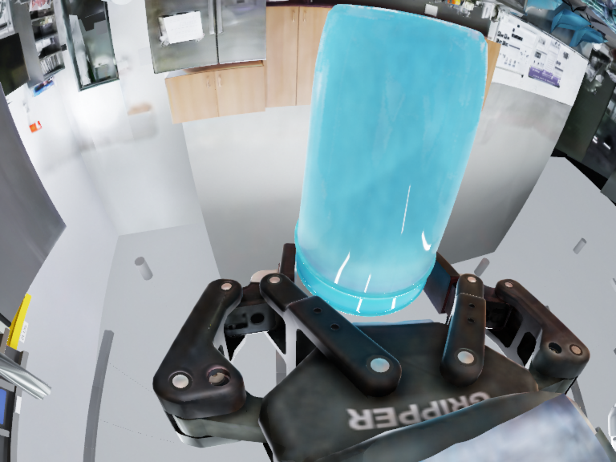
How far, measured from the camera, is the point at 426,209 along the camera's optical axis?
0.295 ft

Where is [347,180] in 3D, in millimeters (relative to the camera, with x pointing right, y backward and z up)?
(12, -89, 16)

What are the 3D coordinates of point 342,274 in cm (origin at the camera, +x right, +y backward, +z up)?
(1.4, -11.6, -1.8)

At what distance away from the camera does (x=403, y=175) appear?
0.264ft

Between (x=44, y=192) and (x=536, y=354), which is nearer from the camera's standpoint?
(x=536, y=354)

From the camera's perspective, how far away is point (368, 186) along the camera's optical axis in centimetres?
8.6

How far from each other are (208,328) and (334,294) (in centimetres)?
6.0

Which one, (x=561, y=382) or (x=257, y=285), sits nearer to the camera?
(x=561, y=382)

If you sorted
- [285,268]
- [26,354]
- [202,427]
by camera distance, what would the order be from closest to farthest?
[202,427], [285,268], [26,354]

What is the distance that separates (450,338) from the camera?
7.4cm

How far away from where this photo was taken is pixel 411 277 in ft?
0.380

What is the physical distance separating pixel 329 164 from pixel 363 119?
2.1 cm

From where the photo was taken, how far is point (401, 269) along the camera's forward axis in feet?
0.356

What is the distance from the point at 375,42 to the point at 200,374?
9.5 cm

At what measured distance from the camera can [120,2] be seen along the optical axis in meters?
0.297

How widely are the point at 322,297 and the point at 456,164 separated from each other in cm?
8.2

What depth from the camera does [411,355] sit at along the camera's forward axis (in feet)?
0.250
